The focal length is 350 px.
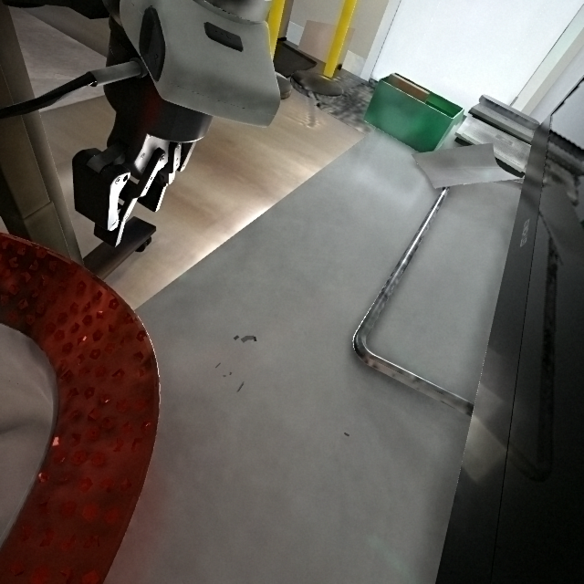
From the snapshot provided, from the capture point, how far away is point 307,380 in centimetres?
28.6

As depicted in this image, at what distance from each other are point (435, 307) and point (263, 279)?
18.9 cm

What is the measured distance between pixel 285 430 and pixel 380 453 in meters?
0.074

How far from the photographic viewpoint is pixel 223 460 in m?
0.233

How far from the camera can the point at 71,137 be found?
1.347 m

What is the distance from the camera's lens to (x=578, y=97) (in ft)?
1.895

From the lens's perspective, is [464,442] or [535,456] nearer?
[535,456]

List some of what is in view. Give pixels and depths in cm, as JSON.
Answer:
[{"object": "paper", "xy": [468, 169], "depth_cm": 59.0}, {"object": "green box", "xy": [402, 122], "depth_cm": 60.5}]

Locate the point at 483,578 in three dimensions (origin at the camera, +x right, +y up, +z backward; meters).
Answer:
(0.087, -0.131, -0.162)

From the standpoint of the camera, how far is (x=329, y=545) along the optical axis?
0.719 feet

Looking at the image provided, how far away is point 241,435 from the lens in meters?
0.246

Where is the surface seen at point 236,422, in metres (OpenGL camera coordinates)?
(-0.039, -0.092, -0.251)

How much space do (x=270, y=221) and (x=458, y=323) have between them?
0.231 m

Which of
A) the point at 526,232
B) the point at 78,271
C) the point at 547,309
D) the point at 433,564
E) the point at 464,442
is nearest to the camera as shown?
the point at 78,271

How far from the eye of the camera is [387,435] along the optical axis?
27.4 centimetres

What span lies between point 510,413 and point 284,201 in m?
0.314

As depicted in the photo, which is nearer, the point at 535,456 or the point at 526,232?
the point at 535,456

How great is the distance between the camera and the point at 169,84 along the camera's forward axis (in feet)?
0.539
